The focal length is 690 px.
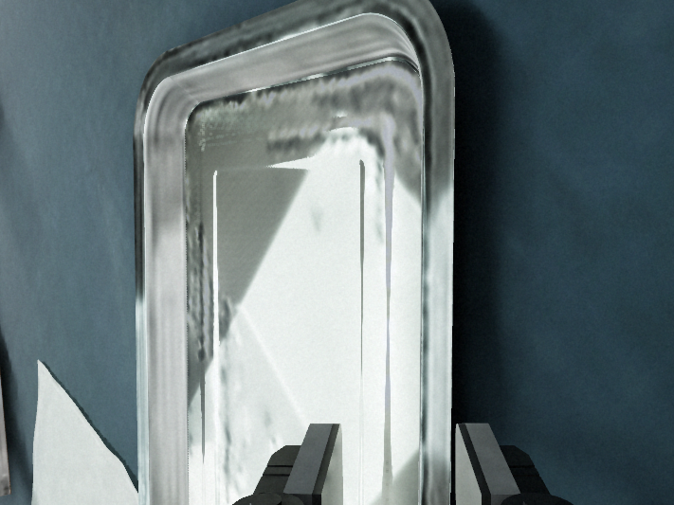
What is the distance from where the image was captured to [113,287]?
37.8 centimetres

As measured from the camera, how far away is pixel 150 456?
31.2 cm

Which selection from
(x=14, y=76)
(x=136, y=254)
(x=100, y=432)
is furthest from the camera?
(x=14, y=76)

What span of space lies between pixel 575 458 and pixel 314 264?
0.351 feet

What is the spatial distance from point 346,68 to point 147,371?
0.169 meters

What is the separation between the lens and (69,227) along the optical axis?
428 mm

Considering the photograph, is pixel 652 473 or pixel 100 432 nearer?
pixel 652 473

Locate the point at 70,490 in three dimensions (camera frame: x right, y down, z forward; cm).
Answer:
(-16.7, 15.0, 43.9)

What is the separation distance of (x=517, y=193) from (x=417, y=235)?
3.4cm

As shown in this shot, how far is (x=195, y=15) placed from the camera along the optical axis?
297mm

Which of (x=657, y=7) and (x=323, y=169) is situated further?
(x=323, y=169)

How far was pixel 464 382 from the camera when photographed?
0.618ft

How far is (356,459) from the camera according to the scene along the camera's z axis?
22.1 cm

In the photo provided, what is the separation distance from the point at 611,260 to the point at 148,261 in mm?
211

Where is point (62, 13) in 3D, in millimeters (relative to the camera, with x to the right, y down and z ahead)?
(-167, -145, 425)

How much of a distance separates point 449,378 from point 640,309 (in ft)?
0.158

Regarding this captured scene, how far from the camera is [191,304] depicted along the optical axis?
304mm

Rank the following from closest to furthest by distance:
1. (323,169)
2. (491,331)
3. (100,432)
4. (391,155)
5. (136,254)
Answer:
1. (491,331)
2. (391,155)
3. (323,169)
4. (136,254)
5. (100,432)

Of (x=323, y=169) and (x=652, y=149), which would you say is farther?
(x=323, y=169)

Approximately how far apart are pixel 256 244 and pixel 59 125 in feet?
0.780

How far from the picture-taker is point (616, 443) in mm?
154

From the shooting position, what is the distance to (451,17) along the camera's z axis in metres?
0.187

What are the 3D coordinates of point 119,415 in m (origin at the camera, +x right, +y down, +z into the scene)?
(-0.117, 0.088, 0.378)
